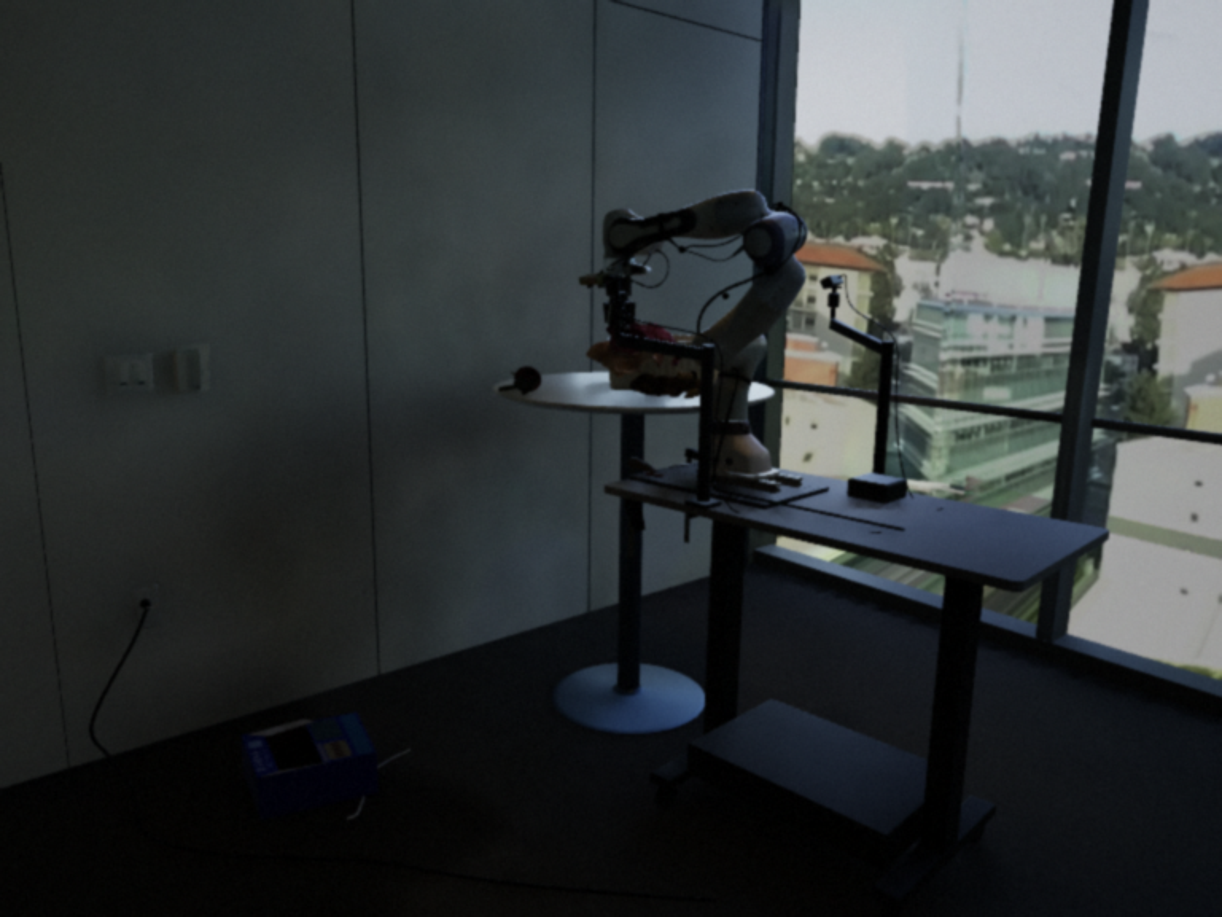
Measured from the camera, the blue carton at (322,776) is 8.1 feet away.
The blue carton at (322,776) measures 1.2 feet across.
